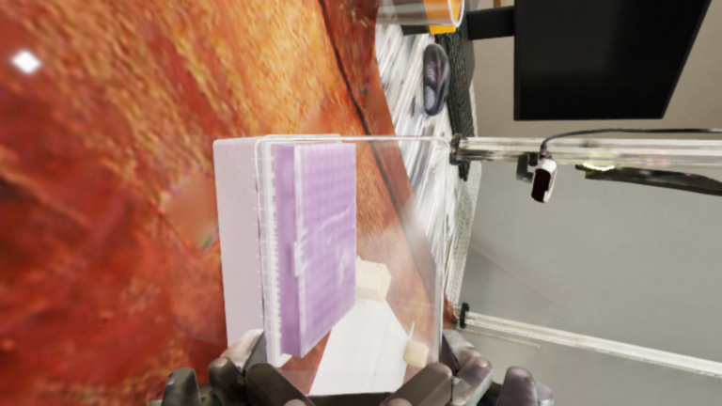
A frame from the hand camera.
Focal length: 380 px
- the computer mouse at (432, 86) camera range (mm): 553
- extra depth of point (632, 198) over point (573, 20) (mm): 365
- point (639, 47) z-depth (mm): 693
